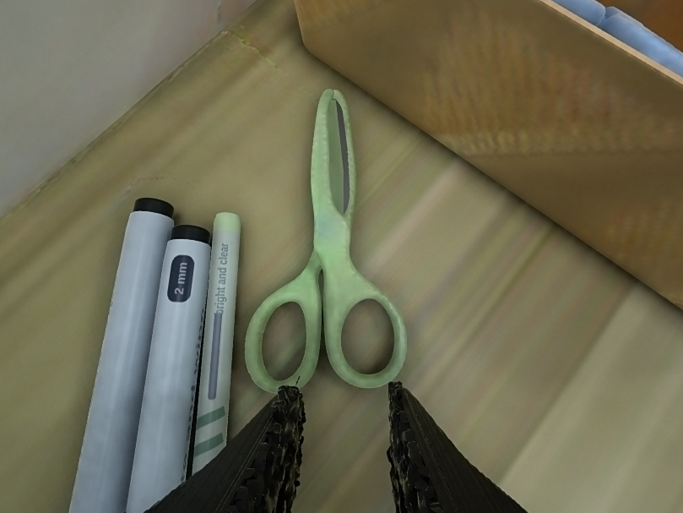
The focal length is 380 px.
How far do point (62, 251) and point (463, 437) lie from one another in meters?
0.18

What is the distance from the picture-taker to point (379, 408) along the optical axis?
0.466 ft

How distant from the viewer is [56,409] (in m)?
0.15

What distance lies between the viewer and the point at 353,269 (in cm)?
14.8

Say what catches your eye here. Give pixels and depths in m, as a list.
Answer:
- green highlighter pen [214, 403]: 0.135 m
- black white marker [165, 454]: 0.127 m
- green scissors [327, 153]: 0.161 m

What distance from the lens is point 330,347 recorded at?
0.14 meters

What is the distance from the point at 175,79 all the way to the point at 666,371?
245 mm

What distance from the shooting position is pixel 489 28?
0.344 feet

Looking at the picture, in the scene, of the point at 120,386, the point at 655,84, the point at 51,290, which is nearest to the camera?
the point at 655,84

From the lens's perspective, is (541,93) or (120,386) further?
(120,386)

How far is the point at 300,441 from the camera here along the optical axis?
3.79 inches

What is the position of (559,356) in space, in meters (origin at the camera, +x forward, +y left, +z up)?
(0.144, -0.085, -0.039)

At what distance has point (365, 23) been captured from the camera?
0.14 metres

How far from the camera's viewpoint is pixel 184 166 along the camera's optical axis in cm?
17.2

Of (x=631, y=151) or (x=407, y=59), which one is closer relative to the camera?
(x=631, y=151)

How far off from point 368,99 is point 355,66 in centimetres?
1.6

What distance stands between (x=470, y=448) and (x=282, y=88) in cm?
17.3

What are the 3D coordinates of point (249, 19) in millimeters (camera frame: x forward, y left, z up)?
(192, 45, 118)
